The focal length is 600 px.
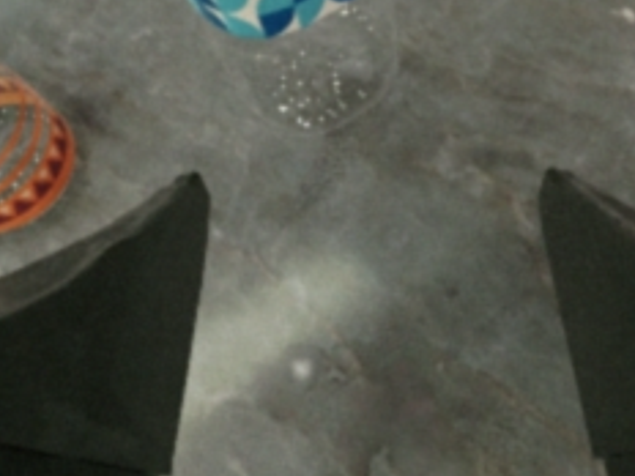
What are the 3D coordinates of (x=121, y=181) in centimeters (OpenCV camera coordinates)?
(-8.1, -2.4, 26.6)

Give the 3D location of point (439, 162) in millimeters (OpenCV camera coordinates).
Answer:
(51, -31, 242)

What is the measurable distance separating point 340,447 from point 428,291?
6.5cm

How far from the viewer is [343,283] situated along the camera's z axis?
0.232 metres

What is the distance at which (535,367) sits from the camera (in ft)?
0.683

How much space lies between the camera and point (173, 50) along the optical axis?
0.285m

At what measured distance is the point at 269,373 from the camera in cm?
22.6

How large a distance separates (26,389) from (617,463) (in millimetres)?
103

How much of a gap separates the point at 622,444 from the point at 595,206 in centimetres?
4.5

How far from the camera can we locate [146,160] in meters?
0.267

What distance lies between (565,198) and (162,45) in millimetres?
219

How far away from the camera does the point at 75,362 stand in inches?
3.58

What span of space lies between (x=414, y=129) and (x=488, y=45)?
53 millimetres

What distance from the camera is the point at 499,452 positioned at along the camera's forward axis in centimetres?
20.1

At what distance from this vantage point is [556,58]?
0.815 ft

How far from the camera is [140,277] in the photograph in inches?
4.47

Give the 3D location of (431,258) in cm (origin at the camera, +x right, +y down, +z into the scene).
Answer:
(4.5, 0.8, 22.9)
